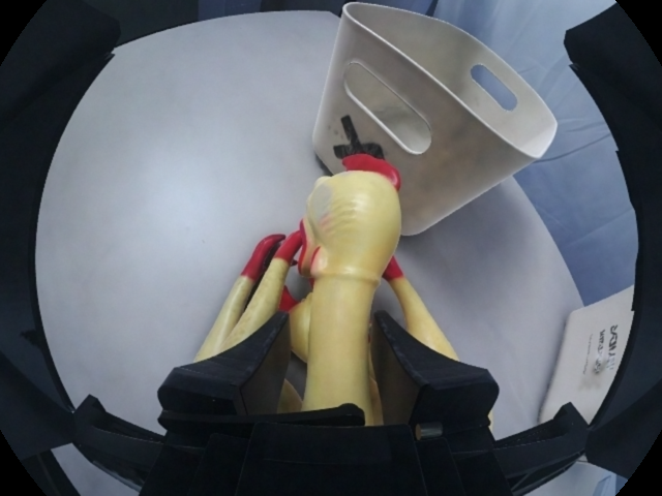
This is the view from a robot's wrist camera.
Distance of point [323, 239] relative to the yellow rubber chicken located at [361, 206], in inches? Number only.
0.9
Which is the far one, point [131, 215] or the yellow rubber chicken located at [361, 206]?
point [131, 215]
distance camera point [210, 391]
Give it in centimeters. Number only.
4.9
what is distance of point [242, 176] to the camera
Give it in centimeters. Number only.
22.1
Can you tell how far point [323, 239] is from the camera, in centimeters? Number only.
11.6
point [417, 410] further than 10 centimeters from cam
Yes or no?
No
